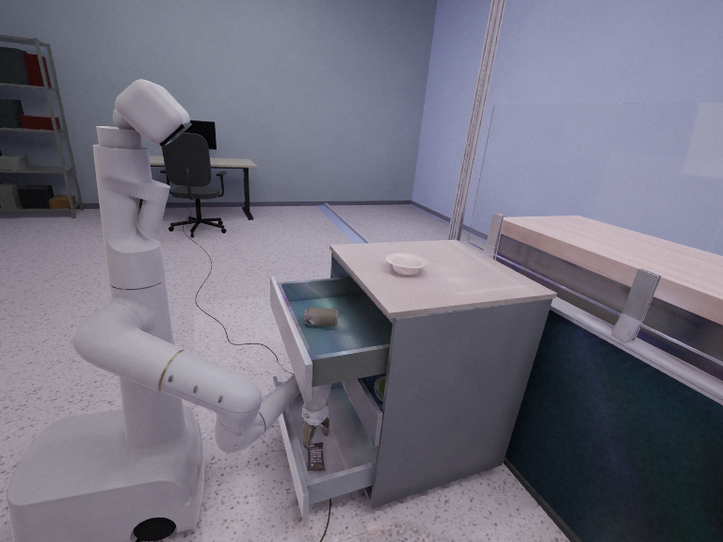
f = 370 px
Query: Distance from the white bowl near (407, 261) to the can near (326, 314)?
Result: 0.36 m.
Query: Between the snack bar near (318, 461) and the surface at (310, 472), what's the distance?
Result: 0.05 m.
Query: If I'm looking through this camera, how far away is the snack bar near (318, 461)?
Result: 1.38 m.
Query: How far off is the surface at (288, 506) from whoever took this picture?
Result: 1.38 m.
